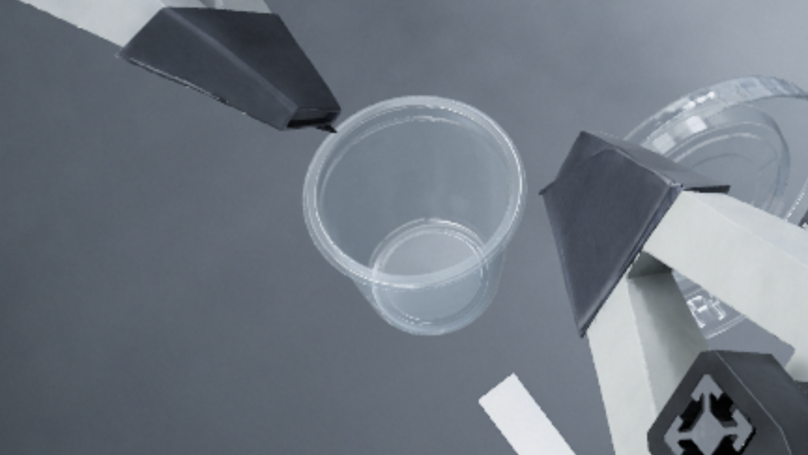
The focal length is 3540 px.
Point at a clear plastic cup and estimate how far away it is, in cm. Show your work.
Location: (453, 167)
Edge pixels: (344, 120), (499, 282)
Apparent size = sqrt((499 - 344)^2 + (282 - 120)^2) = 224 px
Actual size ≈ 4.4 cm
Distance = focal length * actual size / apparent size = 3540 * 4.4 / 224 = 69.5 cm
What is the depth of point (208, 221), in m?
0.725
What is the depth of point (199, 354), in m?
0.710
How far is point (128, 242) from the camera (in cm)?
72.4
